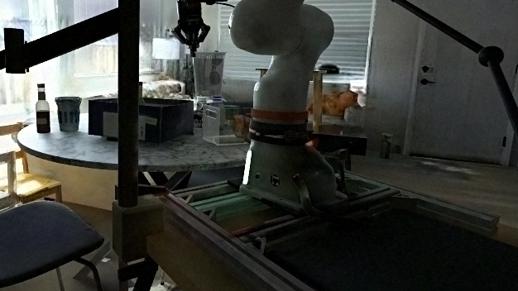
The depth at the grey party cup at (71, 121) is 1.30 meters.
In real life, the plastic tub at (205, 80) is about 0.14 meters long.
The plastic tub at (205, 80) has a width of 0.09 meters.
